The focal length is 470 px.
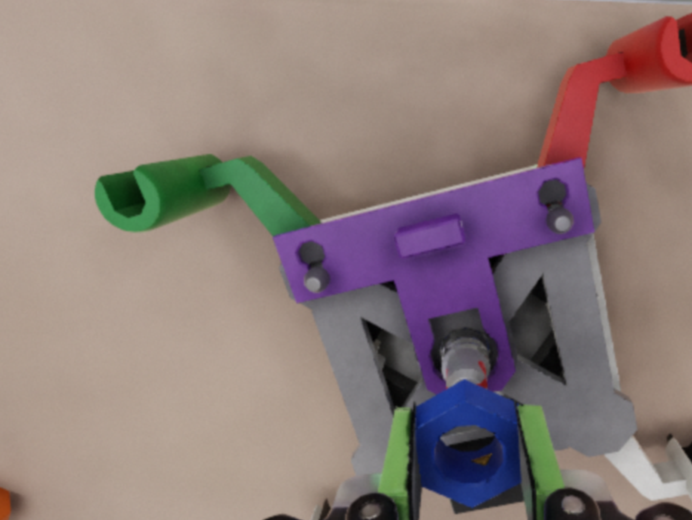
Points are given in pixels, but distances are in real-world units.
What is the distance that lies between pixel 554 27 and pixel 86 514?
392mm

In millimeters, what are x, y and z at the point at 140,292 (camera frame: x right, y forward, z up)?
(-106, 281, -17)

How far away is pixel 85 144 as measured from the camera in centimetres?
26.2

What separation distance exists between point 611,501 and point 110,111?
263mm

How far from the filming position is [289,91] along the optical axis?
231 mm

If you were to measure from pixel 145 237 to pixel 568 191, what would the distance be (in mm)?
212

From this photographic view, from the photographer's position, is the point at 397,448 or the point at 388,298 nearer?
the point at 397,448

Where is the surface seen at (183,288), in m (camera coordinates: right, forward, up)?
(-0.083, 0.275, -0.015)

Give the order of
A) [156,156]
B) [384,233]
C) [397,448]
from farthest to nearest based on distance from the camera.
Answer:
1. [156,156]
2. [384,233]
3. [397,448]

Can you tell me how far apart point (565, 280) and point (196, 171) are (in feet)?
0.522

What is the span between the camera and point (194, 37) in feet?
0.766

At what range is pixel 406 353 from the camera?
0.758 feet

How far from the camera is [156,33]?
237mm

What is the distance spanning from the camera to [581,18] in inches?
7.53

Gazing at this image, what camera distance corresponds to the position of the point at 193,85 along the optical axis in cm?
24.0

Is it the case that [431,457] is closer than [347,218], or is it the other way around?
[431,457]

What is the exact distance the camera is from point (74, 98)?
0.839 feet

